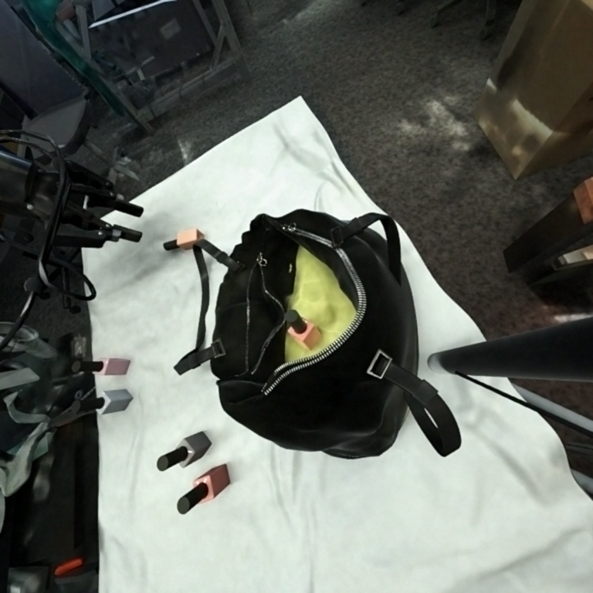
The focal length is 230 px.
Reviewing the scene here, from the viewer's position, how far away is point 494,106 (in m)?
1.163

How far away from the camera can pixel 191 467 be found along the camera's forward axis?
35.6 centimetres

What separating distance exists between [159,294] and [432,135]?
5.416ft

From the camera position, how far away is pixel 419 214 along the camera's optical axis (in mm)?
1225

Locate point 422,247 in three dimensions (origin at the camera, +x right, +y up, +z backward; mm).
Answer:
(630, 245, -1171)

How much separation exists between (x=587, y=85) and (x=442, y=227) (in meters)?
0.585

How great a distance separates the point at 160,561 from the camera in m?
0.330

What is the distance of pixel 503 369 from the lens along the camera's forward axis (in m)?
0.154

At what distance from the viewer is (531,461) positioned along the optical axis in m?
0.252

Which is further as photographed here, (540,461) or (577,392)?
(577,392)

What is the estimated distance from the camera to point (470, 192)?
119.3cm

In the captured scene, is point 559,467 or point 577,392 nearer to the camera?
point 559,467

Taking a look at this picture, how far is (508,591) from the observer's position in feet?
0.794

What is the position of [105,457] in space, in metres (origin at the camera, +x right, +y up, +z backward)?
(-0.320, -0.269, -0.392)

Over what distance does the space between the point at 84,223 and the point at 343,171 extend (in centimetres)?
42.3

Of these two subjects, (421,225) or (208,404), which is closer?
(208,404)

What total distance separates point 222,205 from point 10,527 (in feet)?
2.343

